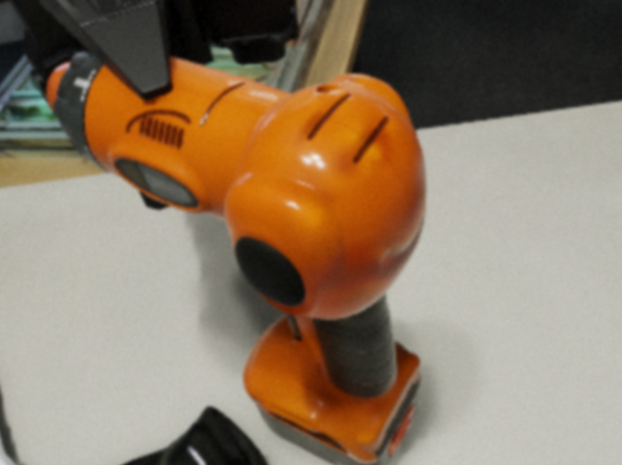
**Can you tell how far the spot at pixel column 547, row 398 is from the camera?
[A] 163.5 centimetres
[B] 36.1 centimetres
[C] 76.8 centimetres**
B

**Between the spot at pixel column 91, row 424 and the orange drill seen at column 351, row 149, how far is it?
[A] 95.2 centimetres
[B] 19.8 centimetres
[C] 33.5 centimetres
[D] 56.4 centimetres**
C

**Please report the distance between the lens and the orange drill seen at column 351, row 149.
[A] 16.8 centimetres
[B] 2.7 centimetres
[C] 9.1 centimetres
[D] 5.0 centimetres**
A

